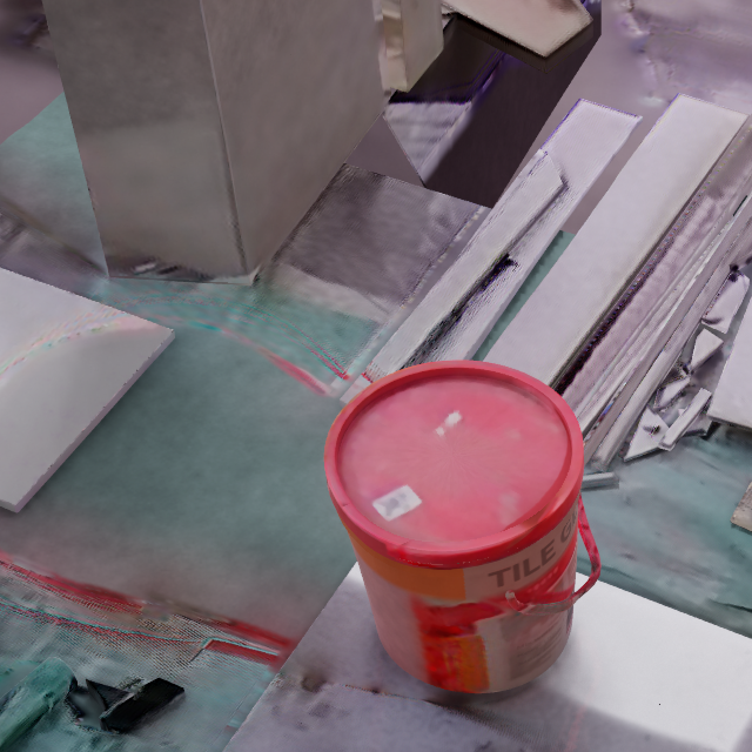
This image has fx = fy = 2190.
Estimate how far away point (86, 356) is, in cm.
245.8
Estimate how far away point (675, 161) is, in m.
2.625
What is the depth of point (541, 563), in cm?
200.9
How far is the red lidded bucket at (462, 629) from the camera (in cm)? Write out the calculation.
Physical size ~ 21.7 cm
Edge pixels: (369, 600), (595, 583)
Size in the image = sqrt((595 - 369)**2 + (600 - 583)**2) = 227 px
Depth = focal length * physical size / size in the image = 2190 * 21.7 / 227 = 209.4 cm
